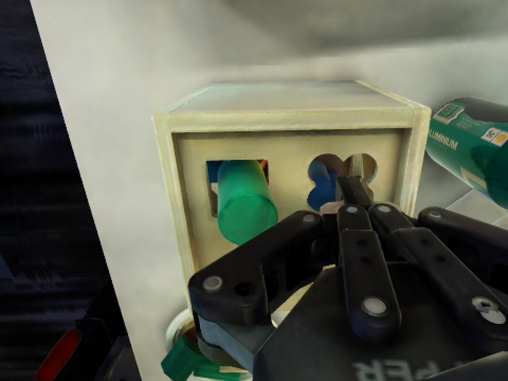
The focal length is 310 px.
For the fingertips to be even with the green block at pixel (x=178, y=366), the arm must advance 9.2 cm.
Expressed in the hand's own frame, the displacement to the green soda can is 10.2 cm to the right, 1.2 cm up and 2.9 cm forward.
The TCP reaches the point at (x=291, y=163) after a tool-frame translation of 3.0 cm to the left, 1.4 cm up and 0.7 cm forward.
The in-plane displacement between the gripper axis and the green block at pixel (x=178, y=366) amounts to 15.7 cm to the left and 27.5 cm down.
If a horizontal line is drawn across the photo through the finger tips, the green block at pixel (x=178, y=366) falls below it.
